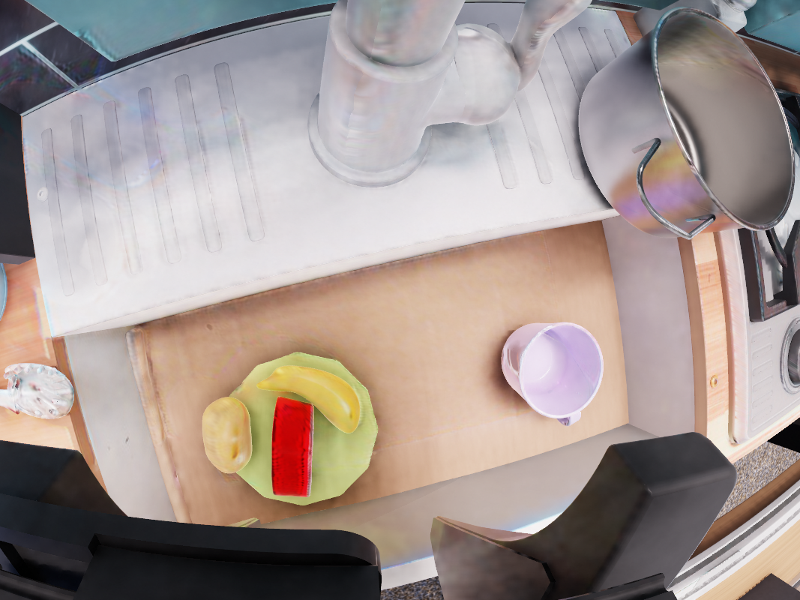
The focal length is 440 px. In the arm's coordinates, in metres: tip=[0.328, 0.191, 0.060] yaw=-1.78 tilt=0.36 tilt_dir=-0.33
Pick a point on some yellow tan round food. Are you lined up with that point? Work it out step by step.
Yellow tan round food: at (228, 427)
Where the gripper would land: (338, 437)
Gap right in the picture ~ -0.062 m
Gap up in the picture ~ 0.014 m
Picture right, in the arm's axes = (cos(yaw), sin(yaw)) = (cos(-1.78), sin(-1.78)) = (-0.208, -0.978)
Picture up, in the arm's axes = (-sin(yaw), cos(yaw)) = (0.978, -0.208)
Move = gap right * picture right + gap up * picture up = -0.062 * (-0.208, -0.978) + 0.014 * (0.978, -0.208) = (0.027, 0.058) m
Target = tip + move = (0.328, 0.191) + (0.027, 0.058) = (0.355, 0.249) m
Length of the move = sqrt(0.027**2 + 0.058**2) = 0.064 m
Lined up (within 0.02 m)? 0.064 >= 0.02, so no
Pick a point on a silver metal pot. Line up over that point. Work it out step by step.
Silver metal pot: at (660, 115)
Where the gripper would land: (338, 437)
Gap right in the picture ~ 0.108 m
Gap up in the picture ~ 0.147 m
Picture right, in the arm's axes = (cos(yaw), sin(yaw)) = (cos(-1.78), sin(-1.78)) = (-0.208, -0.978)
Picture up, in the arm's axes = (-sin(yaw), cos(yaw)) = (0.978, -0.208)
Move = gap right * picture right + gap up * picture up = 0.108 * (-0.208, -0.978) + 0.147 * (0.978, -0.208) = (0.121, -0.136) m
Target = tip + move = (0.328, 0.191) + (0.121, -0.136) = (0.449, 0.055) m
Length of the move = sqrt(0.121**2 + (-0.136)**2) = 0.182 m
Lined up already (within 0.02 m)? 0.182 >= 0.02, so no
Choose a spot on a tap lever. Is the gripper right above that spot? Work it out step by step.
Tap lever: at (481, 67)
Where the gripper would land: (338, 437)
Gap right in the picture ~ 0.043 m
Gap up in the picture ~ 0.155 m
Picture right, in the arm's axes = (cos(yaw), sin(yaw)) = (cos(-1.78), sin(-1.78)) = (-0.208, -0.978)
Picture up, in the arm's axes = (-sin(yaw), cos(yaw)) = (0.978, -0.208)
Move = gap right * picture right + gap up * picture up = 0.043 * (-0.208, -0.978) + 0.155 * (0.978, -0.208) = (0.143, -0.074) m
Target = tip + move = (0.328, 0.191) + (0.143, -0.074) = (0.471, 0.117) m
Length of the move = sqrt(0.143**2 + (-0.074)**2) = 0.161 m
Lined up (within 0.02 m)? 0.161 >= 0.02, so no
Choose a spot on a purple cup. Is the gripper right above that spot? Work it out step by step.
Purple cup: at (564, 354)
Where the gripper would land: (338, 437)
Gap right in the picture ~ 0.143 m
Gap up in the picture ~ 0.049 m
Picture right, in the arm's axes = (cos(yaw), sin(yaw)) = (cos(-1.78), sin(-1.78)) = (-0.208, -0.978)
Picture up, in the arm's axes = (-sin(yaw), cos(yaw)) = (0.978, -0.208)
Move = gap right * picture right + gap up * picture up = 0.143 * (-0.208, -0.978) + 0.049 * (0.978, -0.208) = (0.018, -0.150) m
Target = tip + move = (0.328, 0.191) + (0.018, -0.150) = (0.346, 0.041) m
Length of the move = sqrt(0.018**2 + (-0.150)**2) = 0.151 m
Lined up (within 0.02 m)? 0.151 >= 0.02, so no
